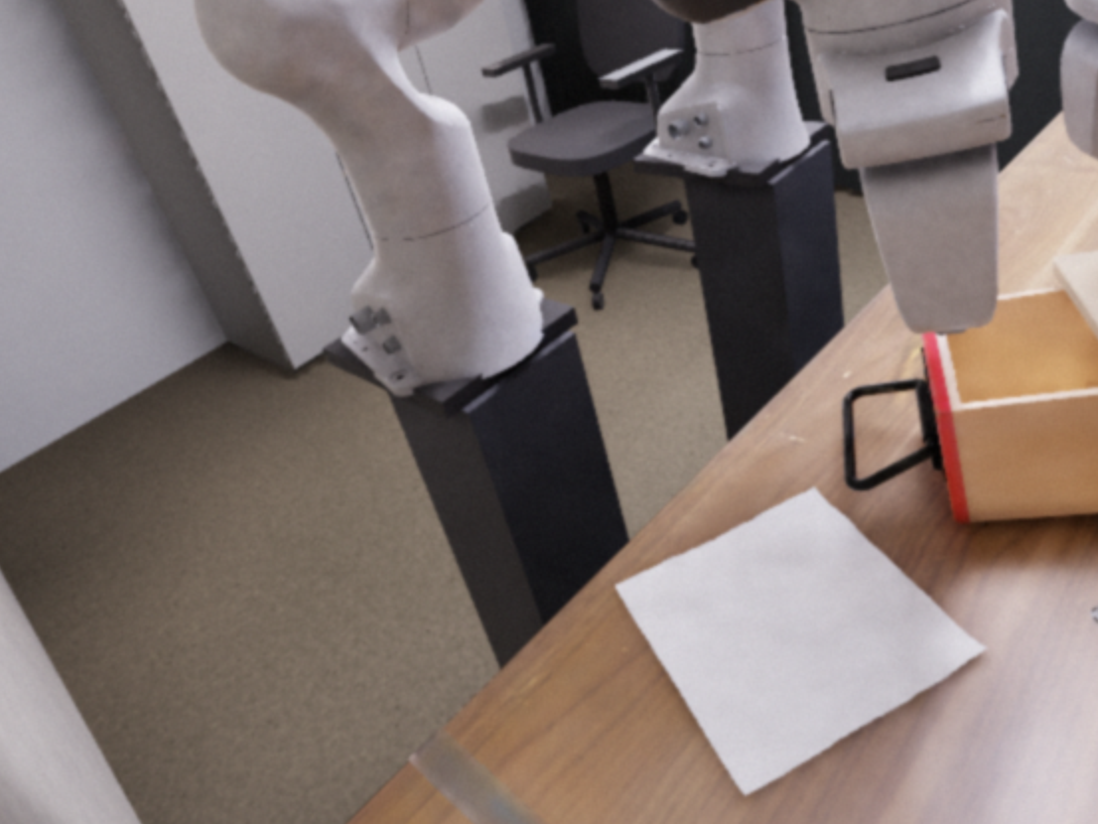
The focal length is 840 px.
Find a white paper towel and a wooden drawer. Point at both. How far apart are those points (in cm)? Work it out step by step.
White paper towel: pixel (741, 632), depth ≈ 48.3 cm
Wooden drawer: pixel (1017, 388), depth ≈ 58.6 cm
Difference across the image ≈ 24.7 cm
Depth difference = 58.6 − 48.3 = 10.3 cm
Total distance = √(difference across the image² + depth difference²) = √(24.7² + 10.3²) = 26.8 cm
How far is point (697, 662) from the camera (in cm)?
47.1
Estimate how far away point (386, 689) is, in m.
1.562
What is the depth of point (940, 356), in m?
0.524
